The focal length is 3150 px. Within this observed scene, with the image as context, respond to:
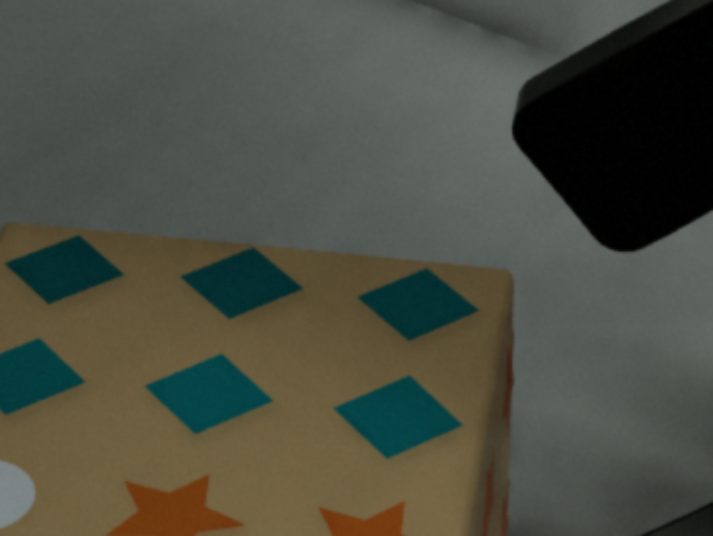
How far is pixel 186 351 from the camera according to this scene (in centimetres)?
32.9

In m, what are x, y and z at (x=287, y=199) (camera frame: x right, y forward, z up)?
(-0.010, 0.456, 0.010)

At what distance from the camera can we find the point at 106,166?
1.516 feet

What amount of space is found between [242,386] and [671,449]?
0.102 metres

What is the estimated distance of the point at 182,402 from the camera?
1.055 ft

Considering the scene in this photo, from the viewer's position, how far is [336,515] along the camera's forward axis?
30.8cm

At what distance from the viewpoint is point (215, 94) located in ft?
1.569

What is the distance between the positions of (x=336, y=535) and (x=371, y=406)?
0.020 m

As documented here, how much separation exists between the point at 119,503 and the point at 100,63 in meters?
0.185

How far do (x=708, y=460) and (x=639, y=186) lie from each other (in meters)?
0.078

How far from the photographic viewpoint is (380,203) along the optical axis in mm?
455

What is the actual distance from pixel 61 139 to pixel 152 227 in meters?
0.027

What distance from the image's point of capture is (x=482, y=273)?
34.1cm

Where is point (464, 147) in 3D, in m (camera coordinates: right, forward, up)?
(0.016, 0.468, 0.018)

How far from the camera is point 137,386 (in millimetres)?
324

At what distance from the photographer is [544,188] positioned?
0.459 metres

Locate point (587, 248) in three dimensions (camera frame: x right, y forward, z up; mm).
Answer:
(33, 447, 3)
